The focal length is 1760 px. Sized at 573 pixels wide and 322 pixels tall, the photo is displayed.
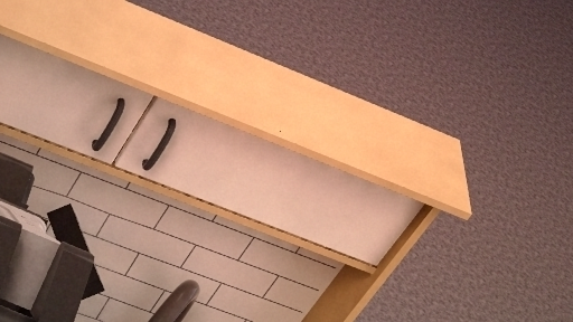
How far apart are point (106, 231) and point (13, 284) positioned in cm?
48.2

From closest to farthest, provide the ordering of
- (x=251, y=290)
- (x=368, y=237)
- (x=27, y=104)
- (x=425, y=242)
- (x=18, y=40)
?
(x=18, y=40) < (x=27, y=104) < (x=368, y=237) < (x=251, y=290) < (x=425, y=242)

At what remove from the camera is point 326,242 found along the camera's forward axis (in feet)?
5.80

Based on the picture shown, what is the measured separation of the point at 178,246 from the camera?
185.1 cm

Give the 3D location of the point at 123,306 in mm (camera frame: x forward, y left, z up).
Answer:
(1906, 177, -158)

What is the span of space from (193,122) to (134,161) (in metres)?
0.07

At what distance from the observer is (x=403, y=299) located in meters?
3.39

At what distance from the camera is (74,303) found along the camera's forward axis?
1.33 meters

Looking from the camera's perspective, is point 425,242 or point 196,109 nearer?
point 196,109

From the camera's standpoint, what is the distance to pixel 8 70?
161.8 cm

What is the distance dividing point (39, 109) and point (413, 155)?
363mm

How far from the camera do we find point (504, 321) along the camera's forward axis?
3.51 meters

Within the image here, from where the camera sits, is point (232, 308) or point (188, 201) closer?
point (188, 201)

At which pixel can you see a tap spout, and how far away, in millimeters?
(179, 309), 1767 millimeters

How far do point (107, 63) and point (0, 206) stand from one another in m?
0.17

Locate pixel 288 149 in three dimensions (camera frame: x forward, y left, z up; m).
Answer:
(1.688, -0.002, 0.011)

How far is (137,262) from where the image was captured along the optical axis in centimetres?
186.4

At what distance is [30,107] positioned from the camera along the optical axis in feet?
5.40
